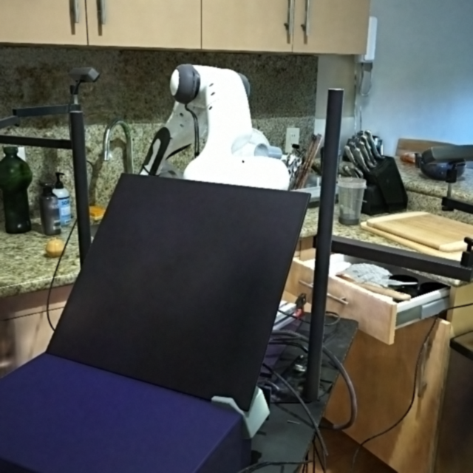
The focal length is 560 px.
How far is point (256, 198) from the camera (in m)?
1.06
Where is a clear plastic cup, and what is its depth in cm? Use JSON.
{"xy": [350, 187], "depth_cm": 194.2}
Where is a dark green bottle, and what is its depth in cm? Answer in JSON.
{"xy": [15, 208], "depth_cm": 180.9}
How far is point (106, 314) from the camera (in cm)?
105.5
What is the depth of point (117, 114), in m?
2.10
